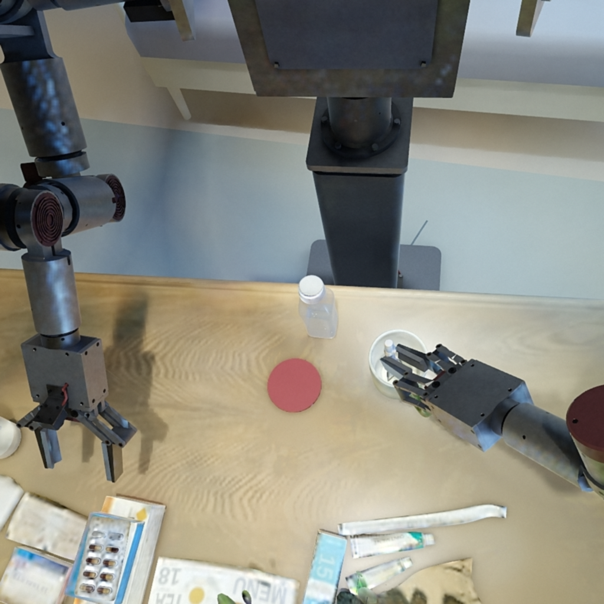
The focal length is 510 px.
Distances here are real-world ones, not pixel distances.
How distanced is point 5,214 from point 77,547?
1.762ft

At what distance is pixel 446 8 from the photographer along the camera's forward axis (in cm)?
56.0

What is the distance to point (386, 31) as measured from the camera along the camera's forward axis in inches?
23.36

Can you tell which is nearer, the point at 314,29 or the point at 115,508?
the point at 314,29

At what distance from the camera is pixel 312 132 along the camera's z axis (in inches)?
34.39

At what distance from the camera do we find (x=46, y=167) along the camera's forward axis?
0.736 meters

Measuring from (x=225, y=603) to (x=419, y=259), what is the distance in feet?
4.100

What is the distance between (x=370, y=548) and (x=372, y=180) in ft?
1.896

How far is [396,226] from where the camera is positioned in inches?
39.34

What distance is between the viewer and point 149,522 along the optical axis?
0.742 metres

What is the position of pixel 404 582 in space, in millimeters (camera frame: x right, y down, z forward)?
(142, 386, 698)

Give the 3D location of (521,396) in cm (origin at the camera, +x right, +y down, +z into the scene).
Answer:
(24.1, 10.4, 55.8)

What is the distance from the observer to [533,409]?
1.688 feet

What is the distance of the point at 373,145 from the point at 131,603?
774mm

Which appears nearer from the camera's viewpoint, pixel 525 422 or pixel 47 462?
pixel 525 422

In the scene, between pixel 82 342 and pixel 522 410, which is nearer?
pixel 522 410

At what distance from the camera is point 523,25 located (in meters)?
0.551

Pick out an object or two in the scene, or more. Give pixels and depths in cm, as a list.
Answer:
- red round coaster [289,389]: 83.1 cm
- flat whitish rectangle [65,525]: 79.7 cm
- pill blister card [95,571]: 69.3 cm
- white wrapped straw [395,521]: 73.2 cm
- tube [377,572]: 70.7 cm
- white box [142,565]: 73.4 cm
